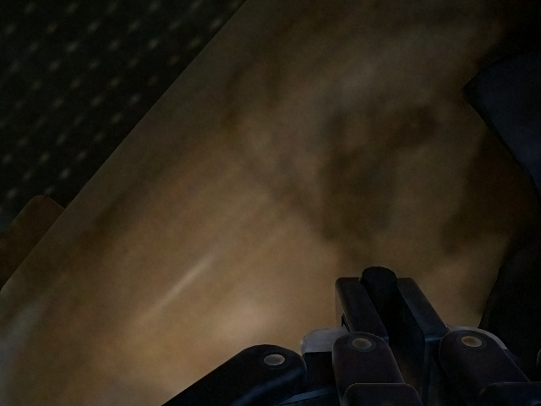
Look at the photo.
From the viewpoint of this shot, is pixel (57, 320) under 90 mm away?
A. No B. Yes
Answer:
A
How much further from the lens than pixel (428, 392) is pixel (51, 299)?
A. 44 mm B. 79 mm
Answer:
B
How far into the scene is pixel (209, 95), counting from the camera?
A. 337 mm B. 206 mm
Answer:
B
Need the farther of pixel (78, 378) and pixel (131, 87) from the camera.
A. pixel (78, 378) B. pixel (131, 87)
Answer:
B
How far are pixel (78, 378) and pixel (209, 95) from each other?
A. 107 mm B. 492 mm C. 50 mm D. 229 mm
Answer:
A
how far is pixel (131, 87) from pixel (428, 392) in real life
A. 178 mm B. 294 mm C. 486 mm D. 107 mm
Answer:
C
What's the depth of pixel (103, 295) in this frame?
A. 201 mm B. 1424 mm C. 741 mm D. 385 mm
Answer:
A
